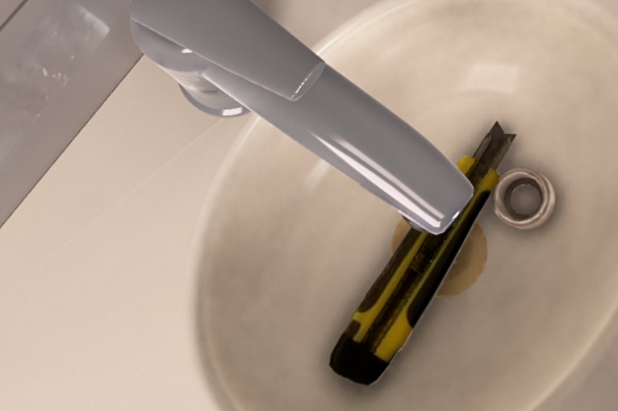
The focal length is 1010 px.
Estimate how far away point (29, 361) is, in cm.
50.1
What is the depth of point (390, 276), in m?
0.57
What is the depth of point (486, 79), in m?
0.61
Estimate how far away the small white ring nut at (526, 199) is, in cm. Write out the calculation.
True span ≈ 3.6 cm
Edges: (496, 184), (551, 212)
Span in the image = √((551 - 496)² + (212 - 184)²) = 62 px
Distance = focal length · true span / span in the image = 1010 · 3.6 / 62 = 58.6 cm
